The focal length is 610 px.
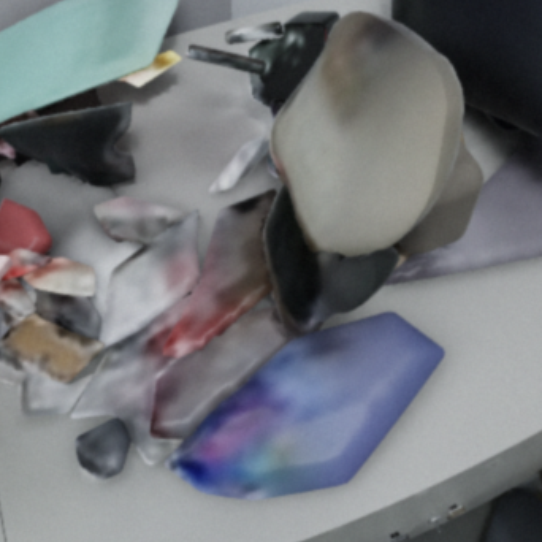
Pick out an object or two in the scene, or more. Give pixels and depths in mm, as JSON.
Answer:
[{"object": "beige rounded slab", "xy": [389, 133], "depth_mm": 398}, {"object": "purple packet", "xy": [268, 425], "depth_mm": 433}]

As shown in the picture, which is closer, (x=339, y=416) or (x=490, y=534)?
(x=339, y=416)

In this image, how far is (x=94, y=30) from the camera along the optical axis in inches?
23.85

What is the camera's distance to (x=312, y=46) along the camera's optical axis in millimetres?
553

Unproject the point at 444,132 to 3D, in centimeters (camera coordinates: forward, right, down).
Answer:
(38.8, 11.6, -9.1)

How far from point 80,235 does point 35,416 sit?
17.0 cm

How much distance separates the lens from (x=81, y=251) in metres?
0.52

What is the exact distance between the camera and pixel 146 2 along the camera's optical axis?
62.1 centimetres

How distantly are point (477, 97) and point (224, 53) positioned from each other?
25.0 centimetres

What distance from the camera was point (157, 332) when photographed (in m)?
0.49

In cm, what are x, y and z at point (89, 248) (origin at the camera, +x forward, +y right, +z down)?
(52.6, -16.1, -1.9)

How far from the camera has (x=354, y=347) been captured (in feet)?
1.49

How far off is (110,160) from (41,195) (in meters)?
0.08

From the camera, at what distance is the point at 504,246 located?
51.8 cm

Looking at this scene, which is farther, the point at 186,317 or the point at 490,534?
the point at 490,534

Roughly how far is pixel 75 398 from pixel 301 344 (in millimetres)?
187

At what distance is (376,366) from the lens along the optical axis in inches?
17.65

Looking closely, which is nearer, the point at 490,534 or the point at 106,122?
the point at 106,122
